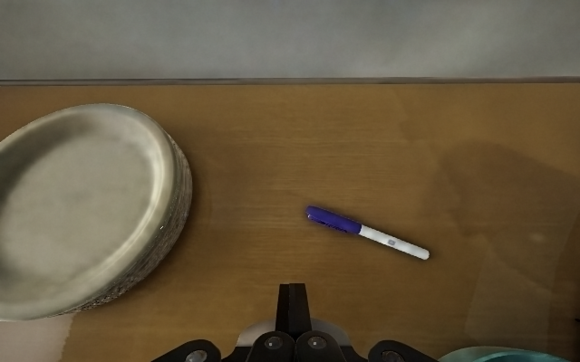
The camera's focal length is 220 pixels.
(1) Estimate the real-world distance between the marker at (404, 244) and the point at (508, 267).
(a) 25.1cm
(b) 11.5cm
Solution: b
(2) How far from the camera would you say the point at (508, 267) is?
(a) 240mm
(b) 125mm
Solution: a
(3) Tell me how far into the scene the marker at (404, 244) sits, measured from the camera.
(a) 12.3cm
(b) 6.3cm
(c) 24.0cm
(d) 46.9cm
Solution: c
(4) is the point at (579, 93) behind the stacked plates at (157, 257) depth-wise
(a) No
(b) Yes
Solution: b
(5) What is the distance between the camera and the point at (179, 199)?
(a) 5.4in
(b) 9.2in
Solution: b
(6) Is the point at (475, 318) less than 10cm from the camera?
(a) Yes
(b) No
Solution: b
